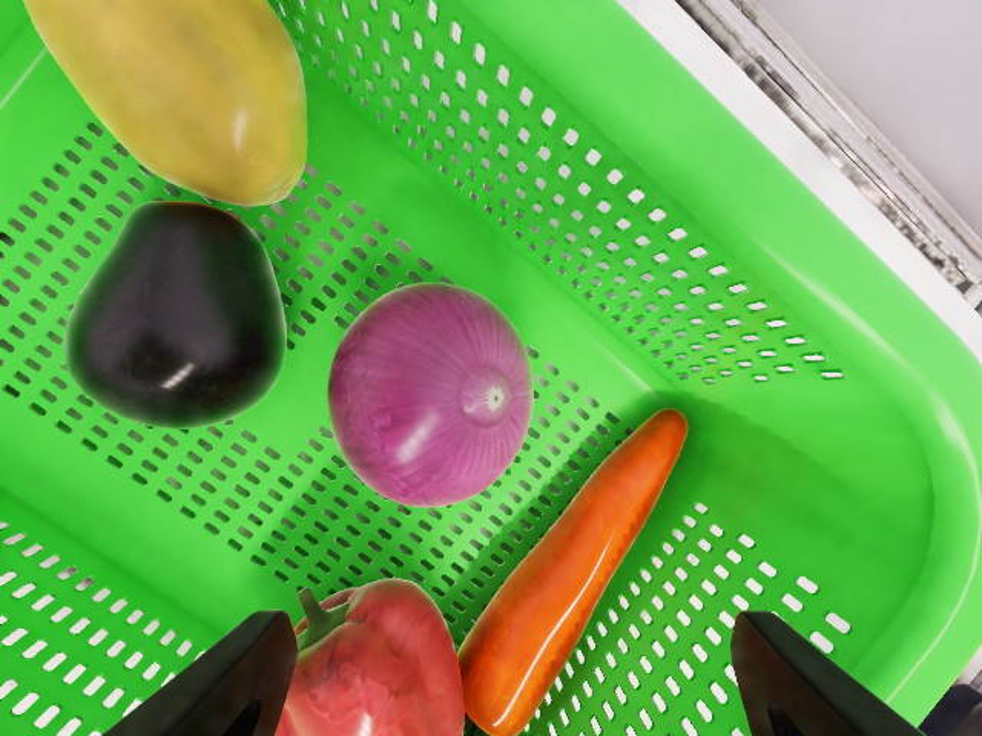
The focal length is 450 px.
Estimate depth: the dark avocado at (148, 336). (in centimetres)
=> approx. 12 cm
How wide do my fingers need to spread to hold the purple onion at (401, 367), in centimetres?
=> approx. 7 cm
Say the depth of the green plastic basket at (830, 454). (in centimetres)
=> approx. 14 cm
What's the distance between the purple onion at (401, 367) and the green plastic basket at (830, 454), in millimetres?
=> approx. 134 mm
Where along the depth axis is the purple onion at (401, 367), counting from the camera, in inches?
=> approx. 5 in
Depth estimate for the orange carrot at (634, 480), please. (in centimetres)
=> approx. 18 cm
